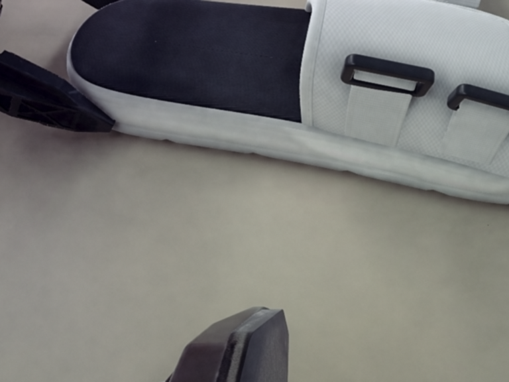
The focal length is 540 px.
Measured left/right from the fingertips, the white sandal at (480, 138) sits 4.2cm to the right.
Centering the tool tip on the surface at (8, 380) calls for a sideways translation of 12.6cm to the left.
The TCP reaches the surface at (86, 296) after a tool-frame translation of 11.0cm to the left, 5.0cm down and 8.6cm forward.
